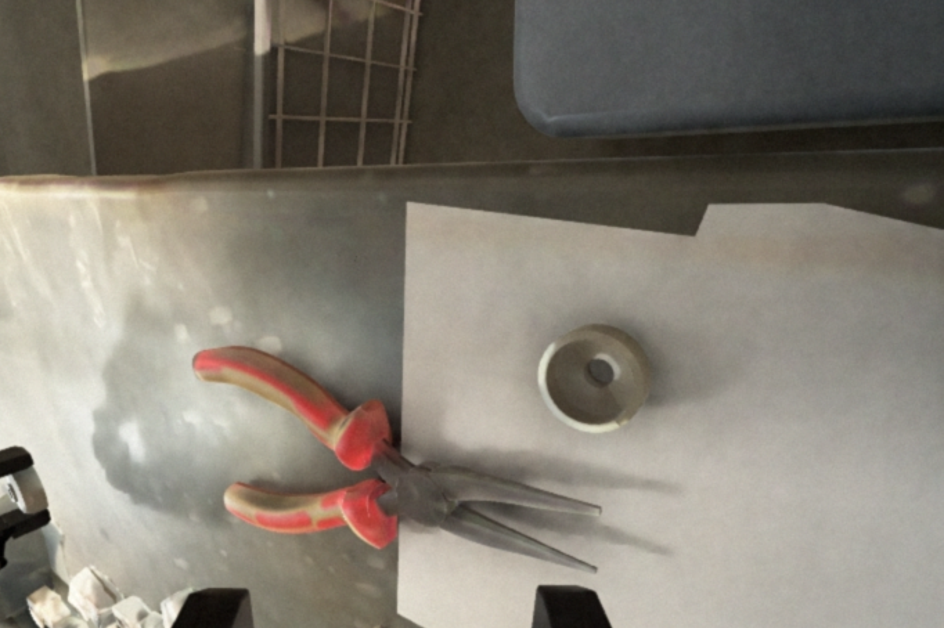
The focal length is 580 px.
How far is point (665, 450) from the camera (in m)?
0.14
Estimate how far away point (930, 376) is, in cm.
10.5
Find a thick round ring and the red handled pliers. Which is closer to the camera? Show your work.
Thick round ring: at (583, 407), depth ≈ 14.0 cm
Red handled pliers: at (438, 487), depth ≈ 16.6 cm
Comparison: 14.0 < 16.6
Closer to the camera: thick round ring
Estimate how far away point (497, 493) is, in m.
0.16
